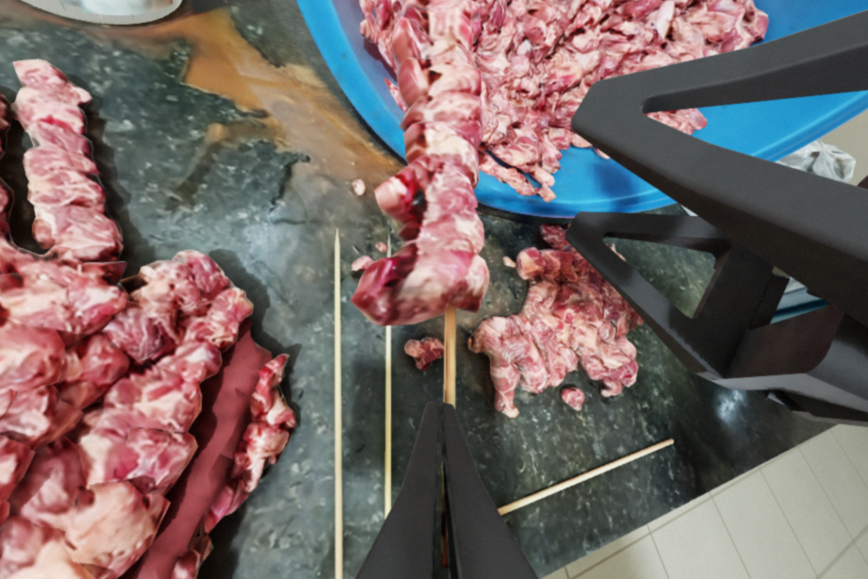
Query: What's the along-axis gap between the gripper tips and the bamboo skewer near [338, 418]? Report lengths in millimetres.
Result: 64 millimetres ahead.
Query: What's the left-right separation from the fingertips to the bamboo skewer near [338, 418]? Report lengths in millimetres.
Result: From here, 64 millimetres left.
